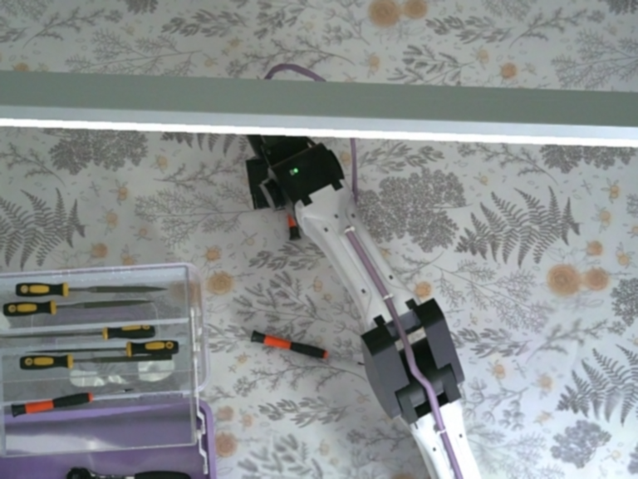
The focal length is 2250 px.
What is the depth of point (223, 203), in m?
2.77
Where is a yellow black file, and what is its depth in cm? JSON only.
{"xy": [129, 333], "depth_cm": 259.6}
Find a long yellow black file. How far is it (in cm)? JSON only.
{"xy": [53, 290], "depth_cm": 260.9}
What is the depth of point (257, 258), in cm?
275.7
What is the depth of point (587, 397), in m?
2.74
